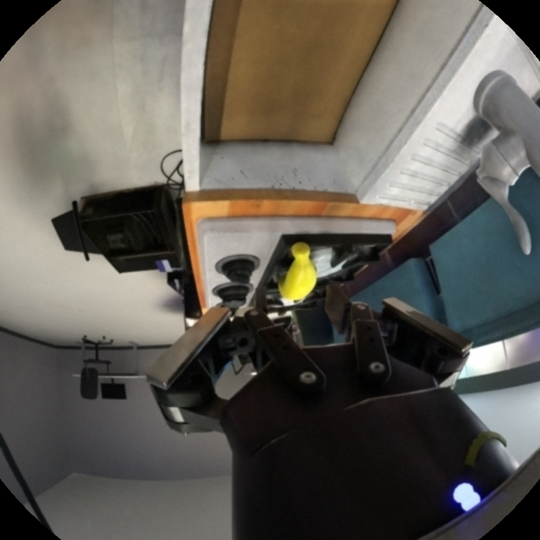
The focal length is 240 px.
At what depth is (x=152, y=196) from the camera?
2.575ft

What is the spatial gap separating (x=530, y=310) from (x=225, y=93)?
0.309 meters

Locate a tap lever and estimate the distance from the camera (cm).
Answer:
[496,184], 10.2 cm

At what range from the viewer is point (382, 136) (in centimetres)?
16.7

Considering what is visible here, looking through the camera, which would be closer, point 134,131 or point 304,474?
point 304,474

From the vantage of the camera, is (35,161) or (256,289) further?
(35,161)

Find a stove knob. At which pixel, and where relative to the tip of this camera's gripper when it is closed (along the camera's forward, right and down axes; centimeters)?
(229,293), offset (13.5, -7.3, 1.3)

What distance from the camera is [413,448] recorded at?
0.026m

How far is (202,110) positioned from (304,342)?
46.3cm

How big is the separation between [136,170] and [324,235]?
0.810 metres

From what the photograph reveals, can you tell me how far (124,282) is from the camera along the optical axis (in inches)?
60.72

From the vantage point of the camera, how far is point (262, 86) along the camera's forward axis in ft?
0.530

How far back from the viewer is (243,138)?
0.685 ft

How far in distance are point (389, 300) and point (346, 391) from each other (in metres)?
0.072

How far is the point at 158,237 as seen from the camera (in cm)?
103.0

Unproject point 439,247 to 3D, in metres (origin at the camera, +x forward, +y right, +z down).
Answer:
(0.205, 0.180, -0.024)

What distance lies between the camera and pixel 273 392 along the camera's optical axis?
0.072 m

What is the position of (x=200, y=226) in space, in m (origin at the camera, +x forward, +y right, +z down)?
(0.193, -0.059, -0.037)

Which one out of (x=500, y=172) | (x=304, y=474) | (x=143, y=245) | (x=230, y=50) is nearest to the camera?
(x=304, y=474)
